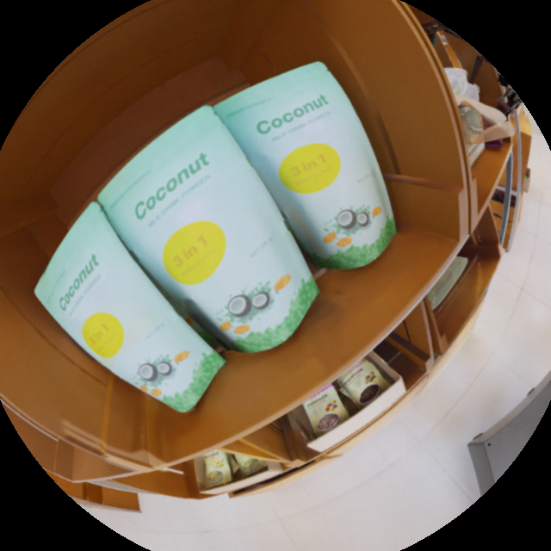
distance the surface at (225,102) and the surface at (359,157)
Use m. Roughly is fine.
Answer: 0.15 metres
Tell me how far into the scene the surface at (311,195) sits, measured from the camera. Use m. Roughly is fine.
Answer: 0.19 metres
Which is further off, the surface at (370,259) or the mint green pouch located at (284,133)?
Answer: The surface at (370,259)
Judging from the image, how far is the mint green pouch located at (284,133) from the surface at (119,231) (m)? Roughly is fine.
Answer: 0.19 metres
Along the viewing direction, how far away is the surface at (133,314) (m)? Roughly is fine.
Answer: 0.16 metres
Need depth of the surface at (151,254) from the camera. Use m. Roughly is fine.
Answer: 0.17 metres
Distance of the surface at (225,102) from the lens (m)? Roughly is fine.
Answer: 0.16 metres
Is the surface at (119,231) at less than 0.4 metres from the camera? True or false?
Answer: True
